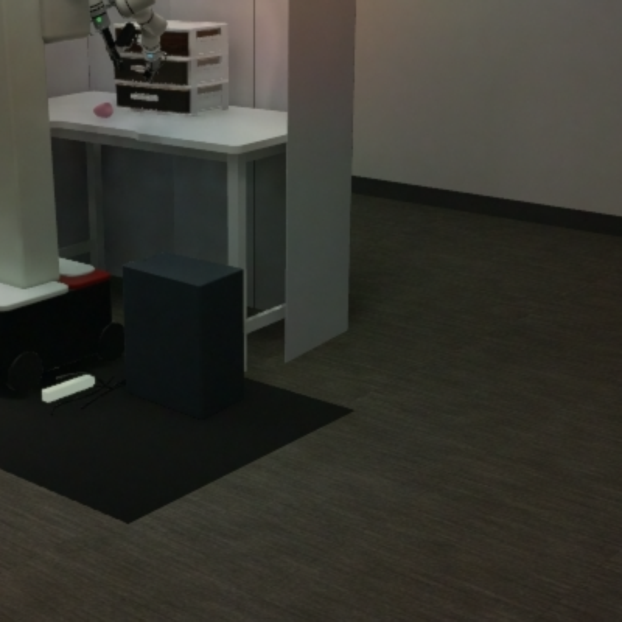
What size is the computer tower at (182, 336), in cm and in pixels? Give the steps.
Actual size ≈ 47.7 cm
Edges: (182, 255), (182, 413)
Size in pixels = 413 − 255 = 158 px
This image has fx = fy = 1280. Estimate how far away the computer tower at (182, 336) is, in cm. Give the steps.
Depth = focal length × actual size ÷ size in pixels = 1280 × 47.7 ÷ 158 = 386.4 cm
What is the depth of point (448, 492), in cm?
323.7
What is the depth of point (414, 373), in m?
4.042
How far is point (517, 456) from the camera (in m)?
3.435
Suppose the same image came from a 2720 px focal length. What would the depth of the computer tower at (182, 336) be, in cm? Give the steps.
Depth = focal length × actual size ÷ size in pixels = 2720 × 47.7 ÷ 158 = 821.2 cm
